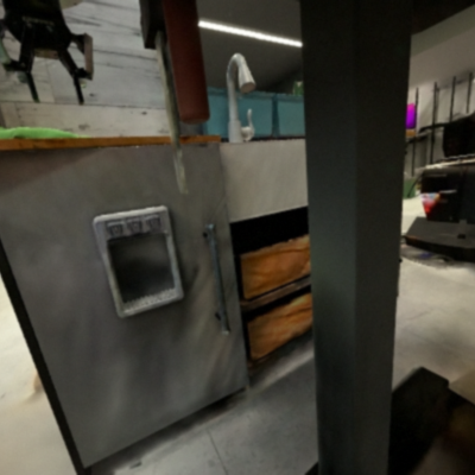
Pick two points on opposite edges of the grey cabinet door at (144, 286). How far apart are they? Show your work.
True span ≈ 50.8 cm
Endpoints: (94, 148), (191, 414)
Apparent span = √((191 − 94)² + (414 − 148)²) = 283 px
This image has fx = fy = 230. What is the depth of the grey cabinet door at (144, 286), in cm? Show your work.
Distance from the camera = focal length × true span ÷ apparent span = 230 × 50.8 ÷ 283 = 41.3 cm
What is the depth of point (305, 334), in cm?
66.6
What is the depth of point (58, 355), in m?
0.354
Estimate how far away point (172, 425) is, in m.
0.506
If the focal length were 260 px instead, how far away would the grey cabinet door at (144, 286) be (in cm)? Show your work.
Distance from the camera = focal length × true span ÷ apparent span = 260 × 50.8 ÷ 283 = 46.7 cm
